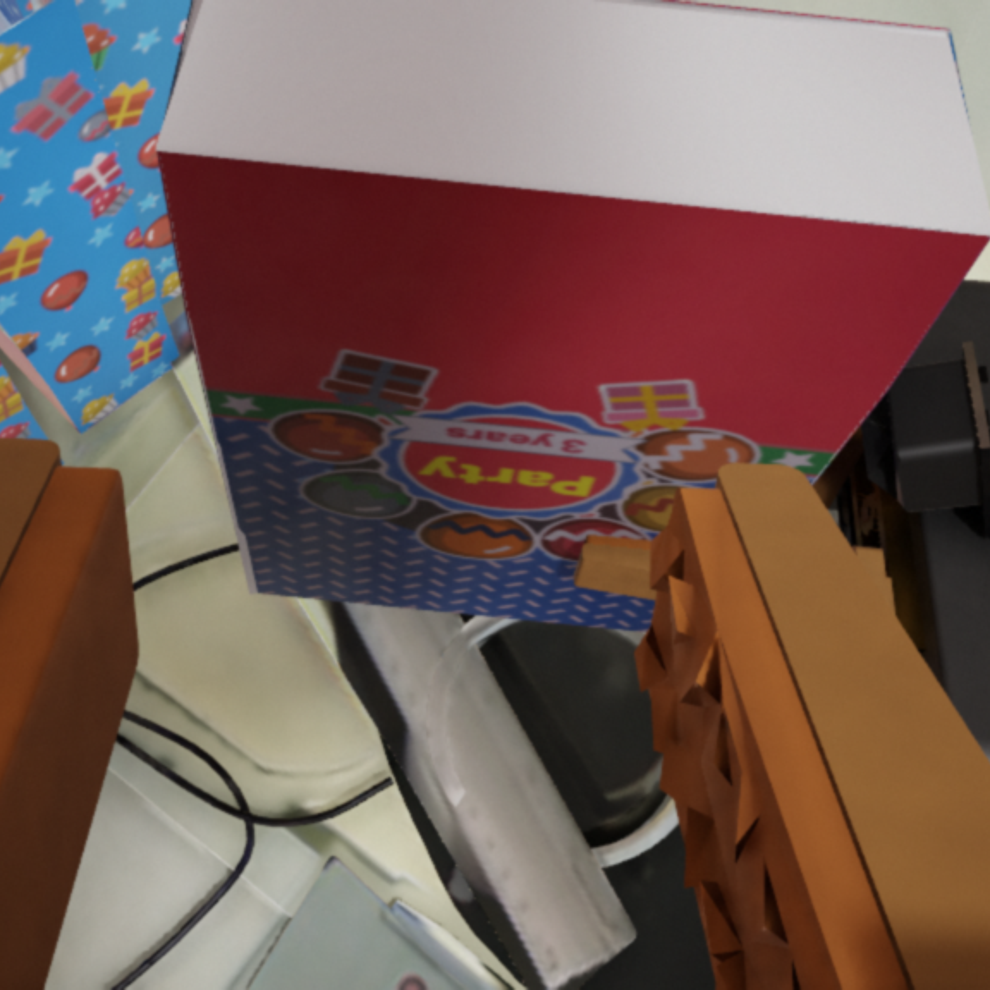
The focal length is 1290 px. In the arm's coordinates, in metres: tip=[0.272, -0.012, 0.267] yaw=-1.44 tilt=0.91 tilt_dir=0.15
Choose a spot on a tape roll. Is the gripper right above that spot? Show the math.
Tape roll: at (468, 636)
Where the gripper would land: (409, 899)
Gap right in the picture ≈ 0.017 m
Gap up in the picture ≈ 0.080 m
Picture right, in the arm's axes = (cos(yaw), sin(yaw)) = (cos(-1.44), sin(-1.44)) = (0.130, -0.991)
Picture up, in the arm's axes = (-sin(yaw), cos(yaw)) = (0.991, 0.130)
Move = gap right · picture right + gap up · picture up = 0.017 · (0.130, -0.991) + 0.080 · (0.991, 0.130) = (0.081, -0.006) m
Goal = tip + move = (0.272, -0.012) + (0.081, -0.006) = (0.353, -0.018) m
Length of the move = √(0.081² + (-0.006)²) = 0.081 m
Lined up (within 0.02 m)? 0.081 ≥ 0.02, so no
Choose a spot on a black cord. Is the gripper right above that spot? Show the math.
Black cord: at (188, 927)
Where the gripper would land: (409, 899)
Gap right in the picture ≈ -0.069 m
Gap up in the picture ≈ -0.010 m
Picture right, in the arm's axes = (cos(yaw), sin(yaw)) = (cos(-1.44), sin(-1.44)) = (0.130, -0.991)
Picture up, in the arm's axes = (-sin(yaw), cos(yaw)) = (0.991, 0.130)
Move = gap right · picture right + gap up · picture up = -0.069 · (0.130, -0.991) + (-0.010) · (0.991, 0.130) = (-0.019, 0.067) m
Goal = tip + move = (0.272, -0.012) + (-0.019, 0.067) = (0.253, 0.055) m
Length of the move = √((-0.019)² + 0.067²) = 0.070 m
Lined up (within 0.02 m)? 0.070 ≥ 0.02, so no
